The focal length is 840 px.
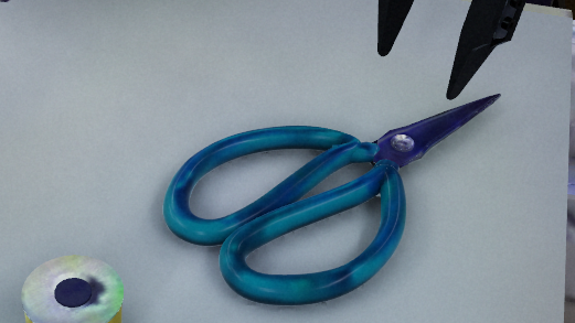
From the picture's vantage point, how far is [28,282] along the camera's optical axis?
31.3 cm

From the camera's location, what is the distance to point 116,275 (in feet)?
1.055

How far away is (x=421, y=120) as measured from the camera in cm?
43.9

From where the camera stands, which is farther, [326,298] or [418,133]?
[418,133]

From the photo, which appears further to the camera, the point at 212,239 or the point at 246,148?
the point at 246,148

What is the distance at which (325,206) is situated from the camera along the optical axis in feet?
1.257

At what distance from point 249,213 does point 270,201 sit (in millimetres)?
12

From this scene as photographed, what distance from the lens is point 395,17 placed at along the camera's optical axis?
39.6 cm

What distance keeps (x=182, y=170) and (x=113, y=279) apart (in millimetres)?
88

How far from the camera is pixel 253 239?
0.366 meters

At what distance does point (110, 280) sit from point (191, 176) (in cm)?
8.7

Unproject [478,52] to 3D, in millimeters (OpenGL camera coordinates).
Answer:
(82, 47, -365)

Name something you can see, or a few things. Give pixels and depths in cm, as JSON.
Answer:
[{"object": "teal handled scissors", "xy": [414, 144], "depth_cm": 42.3}]

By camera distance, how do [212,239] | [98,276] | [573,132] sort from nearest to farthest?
1. [98,276]
2. [212,239]
3. [573,132]

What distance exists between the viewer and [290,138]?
0.421 meters

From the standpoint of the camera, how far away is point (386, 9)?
390mm

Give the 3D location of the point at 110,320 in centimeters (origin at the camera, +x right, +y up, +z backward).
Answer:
(-6.5, -5.9, -30.9)
